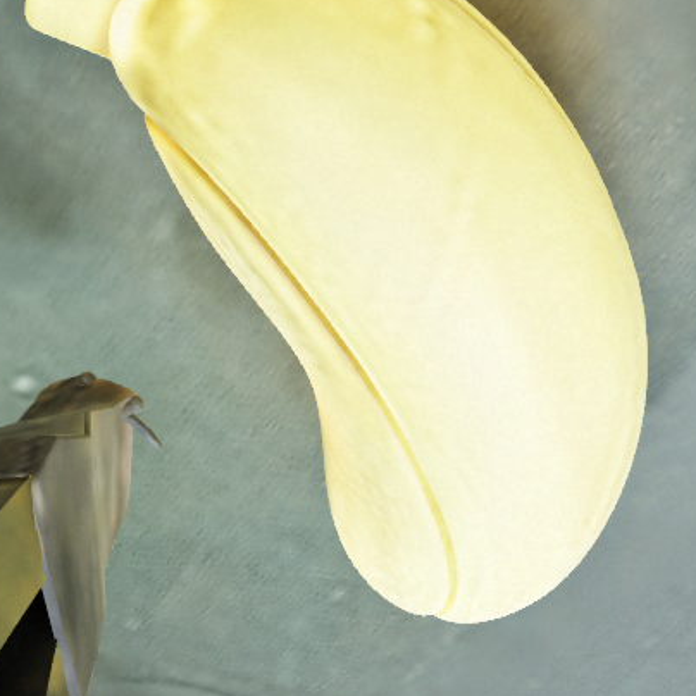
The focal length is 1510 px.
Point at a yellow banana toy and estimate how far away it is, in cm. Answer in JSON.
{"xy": [453, 469], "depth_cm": 13.8}
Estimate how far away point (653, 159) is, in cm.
15.7
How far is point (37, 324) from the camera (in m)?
0.169
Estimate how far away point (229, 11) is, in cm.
11.9
